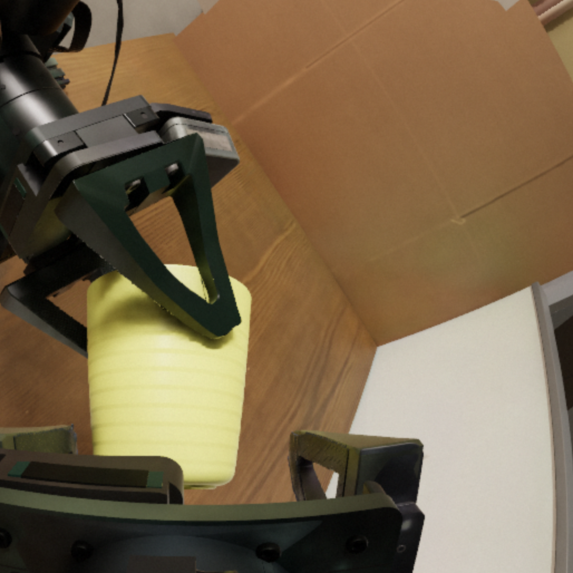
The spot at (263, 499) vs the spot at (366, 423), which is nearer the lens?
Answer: spot at (263, 499)
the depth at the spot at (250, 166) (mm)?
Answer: 902
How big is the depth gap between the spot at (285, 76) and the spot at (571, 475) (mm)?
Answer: 294
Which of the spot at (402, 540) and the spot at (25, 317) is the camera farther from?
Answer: spot at (25, 317)
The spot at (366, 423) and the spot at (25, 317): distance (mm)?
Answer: 742
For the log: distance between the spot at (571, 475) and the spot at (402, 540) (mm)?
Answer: 547
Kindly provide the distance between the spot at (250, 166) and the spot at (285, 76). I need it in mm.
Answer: 187
